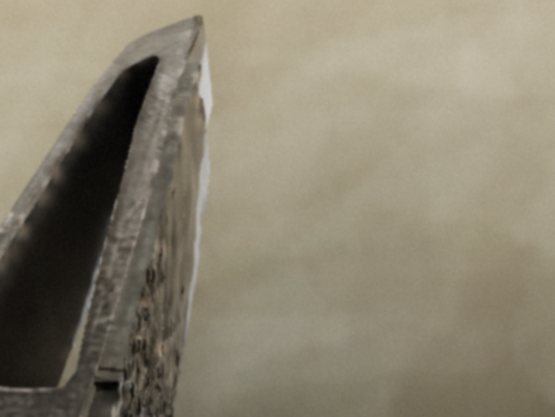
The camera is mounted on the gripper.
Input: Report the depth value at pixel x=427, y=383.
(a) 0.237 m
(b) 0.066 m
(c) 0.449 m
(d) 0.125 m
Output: (d) 0.125 m
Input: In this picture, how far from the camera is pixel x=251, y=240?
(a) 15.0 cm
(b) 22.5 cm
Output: (a) 15.0 cm
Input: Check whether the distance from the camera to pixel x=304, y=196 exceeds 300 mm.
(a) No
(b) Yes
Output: (a) No
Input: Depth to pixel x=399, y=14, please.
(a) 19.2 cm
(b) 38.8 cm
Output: (a) 19.2 cm
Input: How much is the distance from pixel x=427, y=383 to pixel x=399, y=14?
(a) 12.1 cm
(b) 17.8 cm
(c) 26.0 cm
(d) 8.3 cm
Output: (d) 8.3 cm
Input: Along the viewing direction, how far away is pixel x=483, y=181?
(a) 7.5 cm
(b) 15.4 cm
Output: (b) 15.4 cm
